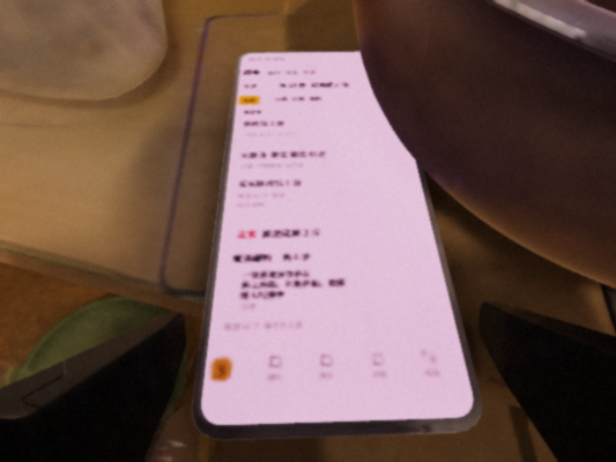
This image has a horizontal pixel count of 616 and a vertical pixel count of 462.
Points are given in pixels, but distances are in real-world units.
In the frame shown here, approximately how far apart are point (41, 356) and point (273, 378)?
0.470 meters

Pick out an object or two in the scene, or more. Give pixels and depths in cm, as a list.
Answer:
- phone (335,357): 10.2 cm

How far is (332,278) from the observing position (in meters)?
0.114

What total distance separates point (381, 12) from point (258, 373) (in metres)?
0.101

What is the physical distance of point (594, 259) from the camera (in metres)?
0.090

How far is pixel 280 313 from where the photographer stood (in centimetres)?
10.8

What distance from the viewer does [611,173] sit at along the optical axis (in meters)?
0.069

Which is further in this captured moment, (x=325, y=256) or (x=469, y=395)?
(x=325, y=256)

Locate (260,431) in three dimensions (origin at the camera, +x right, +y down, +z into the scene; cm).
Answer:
(-1.2, 5.0, 9.3)

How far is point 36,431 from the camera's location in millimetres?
53

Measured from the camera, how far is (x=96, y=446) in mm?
66

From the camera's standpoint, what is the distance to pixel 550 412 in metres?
0.082

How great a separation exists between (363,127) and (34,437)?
13.5 cm

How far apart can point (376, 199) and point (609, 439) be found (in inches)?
3.37

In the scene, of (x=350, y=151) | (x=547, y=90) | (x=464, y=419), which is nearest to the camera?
(x=547, y=90)

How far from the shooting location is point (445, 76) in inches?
3.35

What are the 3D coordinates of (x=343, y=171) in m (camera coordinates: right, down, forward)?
(0.013, -0.022, 0.138)

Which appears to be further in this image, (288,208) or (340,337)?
(288,208)
